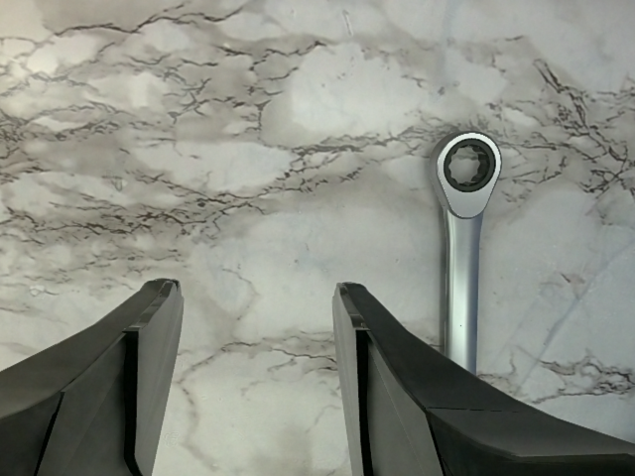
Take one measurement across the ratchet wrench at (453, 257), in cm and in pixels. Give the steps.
True size ≈ 10.4 cm
Edge pixels: (444, 331), (469, 129)
Size in the image = sqrt((469 - 444)^2 + (331 - 129)^2) = 204 px
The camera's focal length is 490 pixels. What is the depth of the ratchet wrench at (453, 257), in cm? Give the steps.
Distance = focal length * true size / size in the image = 490 * 10.4 / 204 = 25.0 cm
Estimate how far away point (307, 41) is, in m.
0.231
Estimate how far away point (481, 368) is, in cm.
27.0
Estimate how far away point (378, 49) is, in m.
0.234
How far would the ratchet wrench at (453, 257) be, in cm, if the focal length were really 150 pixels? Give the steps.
Distance = focal length * true size / size in the image = 150 * 10.4 / 204 = 7.6 cm
